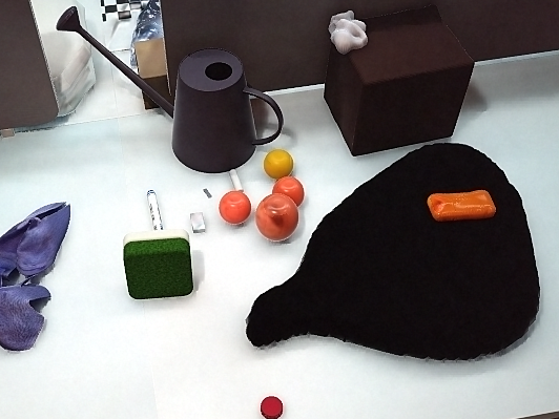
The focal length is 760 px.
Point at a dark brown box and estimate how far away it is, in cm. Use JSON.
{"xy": [395, 82], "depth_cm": 121.2}
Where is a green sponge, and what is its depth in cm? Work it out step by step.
Location: (169, 275)
Opposite edges: (124, 266), (191, 261)
Size in the image = √((191 − 124)² + (266 − 261)²) = 67 px
True size ≈ 10.0 cm
Distance from the camera = focal length × true size / size in the image = 760 × 10.0 / 67 = 113.4 cm
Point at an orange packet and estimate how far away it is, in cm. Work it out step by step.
Location: (442, 212)
Opposite edges: (428, 208), (493, 203)
Size in the image = √((493 − 428)² + (208 − 203)²) = 65 px
True size ≈ 9.8 cm
Distance from the camera = focal length × true size / size in the image = 760 × 9.8 / 65 = 114.6 cm
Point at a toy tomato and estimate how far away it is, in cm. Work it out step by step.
Location: (241, 209)
Opposite edges: (218, 207), (251, 207)
Size in the image = 251 − 218 = 33 px
True size ≈ 5.3 cm
Distance from the camera = focal length × true size / size in the image = 760 × 5.3 / 33 = 122.1 cm
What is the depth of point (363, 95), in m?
1.217
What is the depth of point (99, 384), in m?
1.090
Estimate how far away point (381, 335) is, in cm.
107.4
